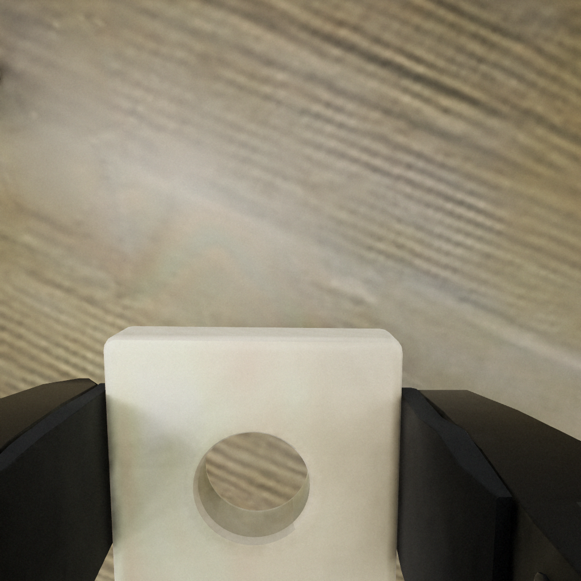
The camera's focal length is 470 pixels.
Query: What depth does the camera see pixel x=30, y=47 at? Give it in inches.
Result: roughly 5.7 in
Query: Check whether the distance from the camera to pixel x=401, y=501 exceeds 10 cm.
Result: no
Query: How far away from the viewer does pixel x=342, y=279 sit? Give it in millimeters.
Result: roughly 153 mm
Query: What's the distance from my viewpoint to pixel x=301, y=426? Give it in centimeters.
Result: roughly 6.7 cm
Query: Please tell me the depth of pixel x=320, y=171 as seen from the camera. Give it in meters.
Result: roughly 0.149 m
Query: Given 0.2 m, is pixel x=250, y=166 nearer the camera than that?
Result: yes
